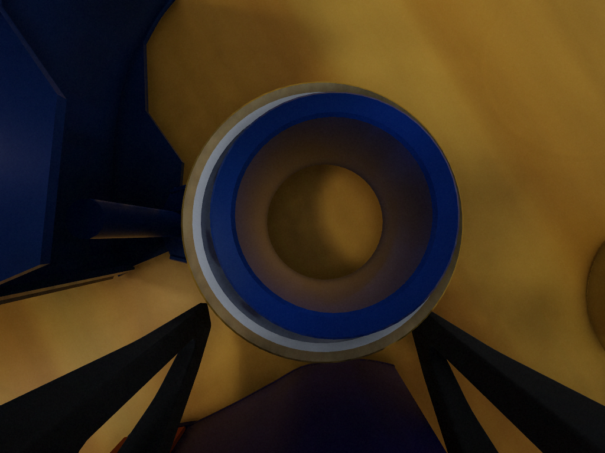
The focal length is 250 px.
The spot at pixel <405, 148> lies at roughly 3 inches from the camera.
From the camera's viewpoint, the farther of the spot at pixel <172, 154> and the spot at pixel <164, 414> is the spot at pixel <172, 154>.
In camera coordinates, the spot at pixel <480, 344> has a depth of 3 inches.
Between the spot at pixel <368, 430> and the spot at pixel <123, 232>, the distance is 4 inches.
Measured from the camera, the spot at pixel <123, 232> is 3 inches away.
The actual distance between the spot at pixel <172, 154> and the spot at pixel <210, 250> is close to 3 inches.
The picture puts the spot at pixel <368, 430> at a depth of 3 inches.
